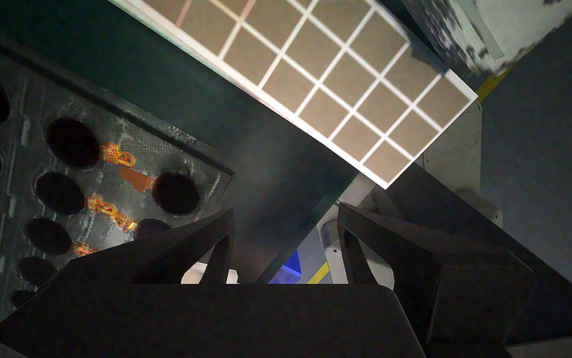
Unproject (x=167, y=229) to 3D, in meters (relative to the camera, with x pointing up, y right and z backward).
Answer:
(-0.048, -0.112, -0.240)

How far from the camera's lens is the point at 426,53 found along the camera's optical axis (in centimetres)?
17.1

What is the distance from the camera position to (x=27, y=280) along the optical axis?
26.9 centimetres

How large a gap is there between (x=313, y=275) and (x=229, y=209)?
121.4 cm

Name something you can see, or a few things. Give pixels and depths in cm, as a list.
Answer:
- dark grey tray (20, 142): 20.7 cm

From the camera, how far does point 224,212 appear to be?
0.11 metres

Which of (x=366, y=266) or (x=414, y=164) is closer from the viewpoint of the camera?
(x=366, y=266)

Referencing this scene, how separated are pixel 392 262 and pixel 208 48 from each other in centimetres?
17.2

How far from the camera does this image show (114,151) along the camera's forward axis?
0.21 meters

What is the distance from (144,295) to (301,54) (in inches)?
6.64

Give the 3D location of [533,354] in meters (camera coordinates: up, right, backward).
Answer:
(-0.165, 0.233, -0.239)

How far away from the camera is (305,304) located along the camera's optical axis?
4.5 cm

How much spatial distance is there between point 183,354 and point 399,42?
197 millimetres

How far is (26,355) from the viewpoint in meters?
0.04

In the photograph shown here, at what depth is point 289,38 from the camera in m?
0.17

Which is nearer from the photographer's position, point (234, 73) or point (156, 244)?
point (156, 244)

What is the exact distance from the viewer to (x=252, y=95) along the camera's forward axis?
0.19 metres
